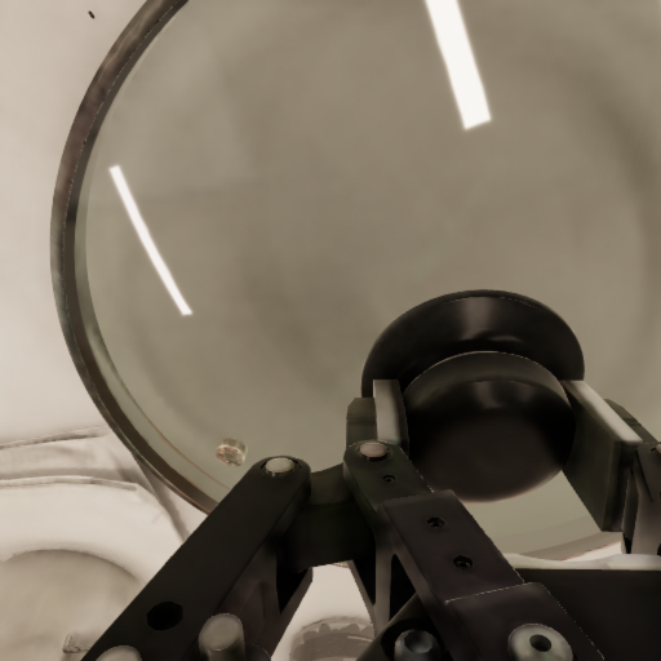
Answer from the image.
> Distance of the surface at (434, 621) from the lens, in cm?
7.8 cm
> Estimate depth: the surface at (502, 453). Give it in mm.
145 mm
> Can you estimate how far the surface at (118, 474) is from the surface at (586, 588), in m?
0.245 m
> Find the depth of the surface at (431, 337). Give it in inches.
6.1 in
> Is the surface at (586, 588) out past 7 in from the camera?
no
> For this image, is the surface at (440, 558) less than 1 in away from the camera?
no
